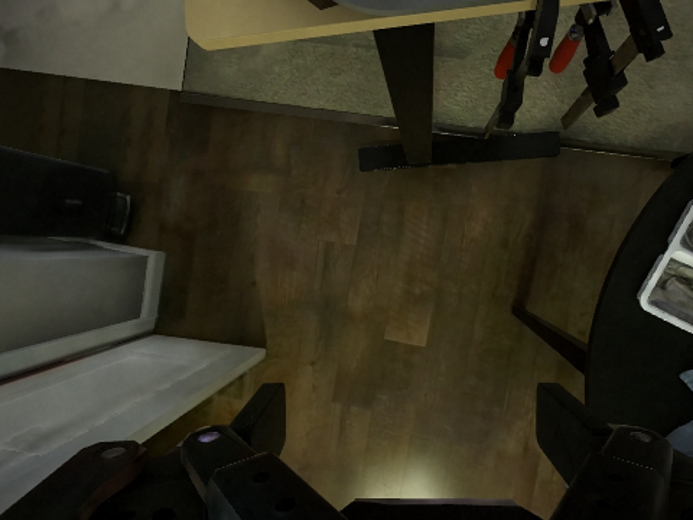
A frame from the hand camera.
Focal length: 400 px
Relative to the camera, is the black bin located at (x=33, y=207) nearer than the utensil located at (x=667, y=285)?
No.
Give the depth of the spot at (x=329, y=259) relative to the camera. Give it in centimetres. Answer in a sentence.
The estimated depth of the spot at (x=329, y=259) from the camera is 143.6 centimetres.
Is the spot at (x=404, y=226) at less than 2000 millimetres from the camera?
Yes.
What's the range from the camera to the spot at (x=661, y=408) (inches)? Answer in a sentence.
The camera is separated from the spot at (x=661, y=408) by 22.7 inches.
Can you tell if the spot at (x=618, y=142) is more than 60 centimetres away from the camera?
Yes.
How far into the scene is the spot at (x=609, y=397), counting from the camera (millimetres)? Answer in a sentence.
The camera sees the spot at (x=609, y=397) at a depth of 593 millimetres.
